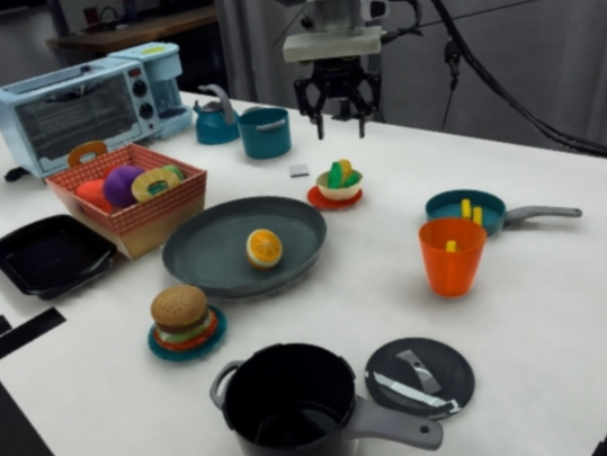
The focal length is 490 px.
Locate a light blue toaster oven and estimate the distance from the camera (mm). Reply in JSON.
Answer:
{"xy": [112, 112], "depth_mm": 1145}

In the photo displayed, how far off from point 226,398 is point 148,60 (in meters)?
0.98

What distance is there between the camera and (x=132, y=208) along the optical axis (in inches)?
28.97

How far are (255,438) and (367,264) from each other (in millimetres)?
307

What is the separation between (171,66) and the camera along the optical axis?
1225 mm

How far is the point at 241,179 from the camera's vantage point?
3.291ft

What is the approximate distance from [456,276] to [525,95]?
1.08 m

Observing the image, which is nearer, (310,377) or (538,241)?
(310,377)

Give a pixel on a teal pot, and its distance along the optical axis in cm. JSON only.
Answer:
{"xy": [257, 123], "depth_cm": 113.2}

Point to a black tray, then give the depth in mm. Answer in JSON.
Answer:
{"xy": [68, 255], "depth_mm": 825}

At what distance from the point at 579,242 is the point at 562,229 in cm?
3.7

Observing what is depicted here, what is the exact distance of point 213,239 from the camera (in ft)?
2.62

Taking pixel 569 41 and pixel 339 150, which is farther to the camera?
pixel 569 41

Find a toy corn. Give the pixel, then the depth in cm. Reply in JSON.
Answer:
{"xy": [341, 177], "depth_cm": 84.5}

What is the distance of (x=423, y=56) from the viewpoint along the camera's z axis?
1591mm

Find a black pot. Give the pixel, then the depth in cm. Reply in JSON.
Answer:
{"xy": [268, 393], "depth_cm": 49.1}

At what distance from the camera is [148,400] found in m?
0.54

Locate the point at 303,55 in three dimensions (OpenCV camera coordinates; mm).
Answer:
(-1, -238, 684)

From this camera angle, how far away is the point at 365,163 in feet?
3.25

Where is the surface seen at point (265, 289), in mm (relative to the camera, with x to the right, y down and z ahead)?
(-51, 82, 648)

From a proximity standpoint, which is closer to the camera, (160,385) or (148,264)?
(160,385)

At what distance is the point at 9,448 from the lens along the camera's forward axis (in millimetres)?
1412
